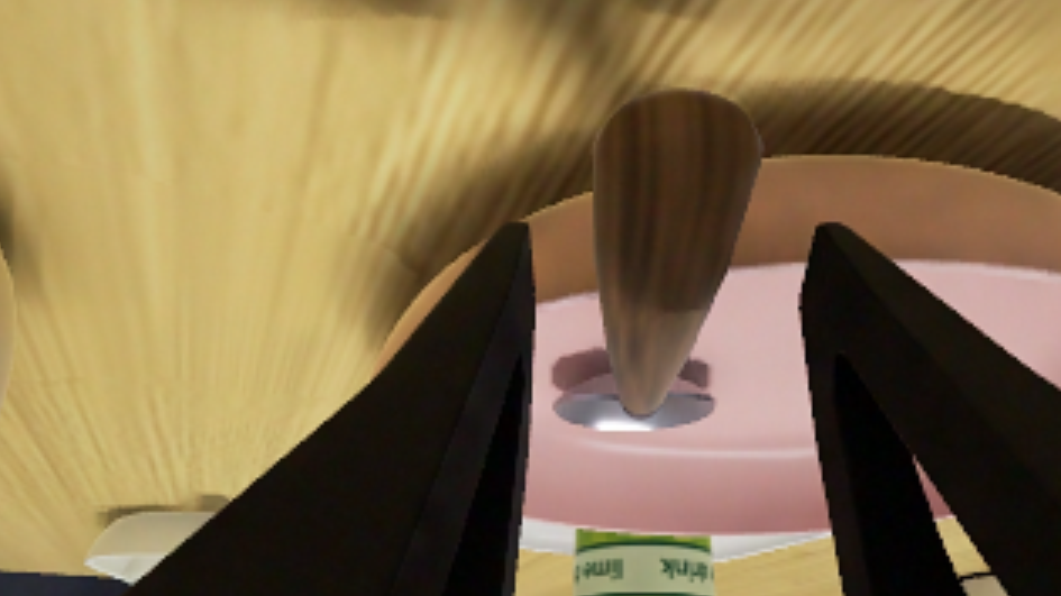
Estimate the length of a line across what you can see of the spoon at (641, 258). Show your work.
True size ≈ 1.5 cm
Endpoints: (592, 250), (727, 272)
Size in pixels = √((727 − 592)² + (272 − 250)²) = 137 px
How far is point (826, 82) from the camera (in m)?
0.127
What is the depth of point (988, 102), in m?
0.131
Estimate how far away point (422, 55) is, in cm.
12.2
